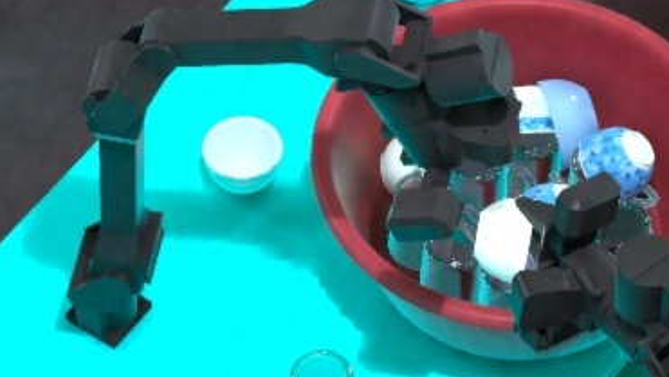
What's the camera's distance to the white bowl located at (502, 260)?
2.79 m from the camera.
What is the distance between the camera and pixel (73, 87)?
Looks like 4.12 m.
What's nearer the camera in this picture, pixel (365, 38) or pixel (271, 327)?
Looks like pixel (365, 38).
